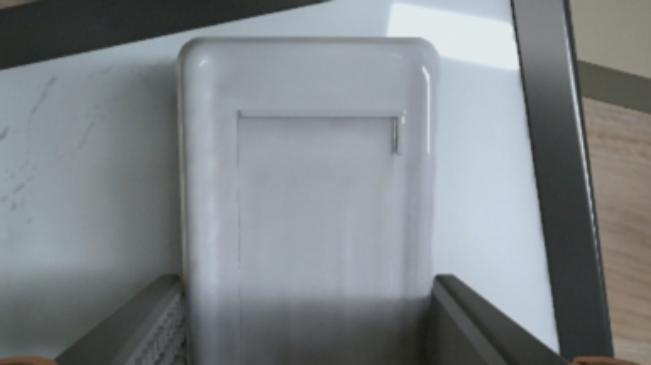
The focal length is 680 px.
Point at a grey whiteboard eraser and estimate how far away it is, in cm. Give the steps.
Position in the image: (276, 247)
Opposite edges: (182, 261), (434, 261)
Size in pixels = 434 - 182 = 252 px
Actual size ≈ 4.9 cm
Distance = focal length * actual size / size in pixels = 680 * 4.9 / 252 = 13.2 cm
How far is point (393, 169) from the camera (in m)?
0.130
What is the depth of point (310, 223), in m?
0.132
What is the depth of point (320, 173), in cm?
13.0
